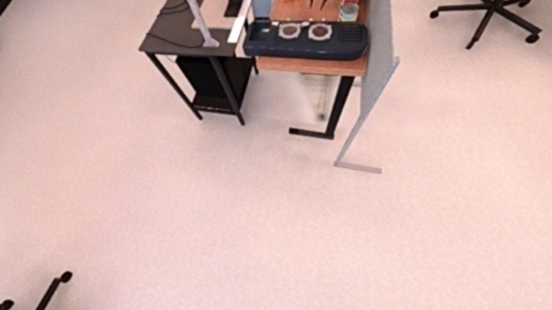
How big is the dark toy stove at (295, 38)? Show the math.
Physical span ≈ 44.6 cm
Edges: (245, 36), (368, 41)
Span in the image = √((368 − 245)² + (41 − 36)²) = 123 px
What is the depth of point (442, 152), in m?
1.269
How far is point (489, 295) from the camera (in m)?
0.976
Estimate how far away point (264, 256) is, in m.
1.186
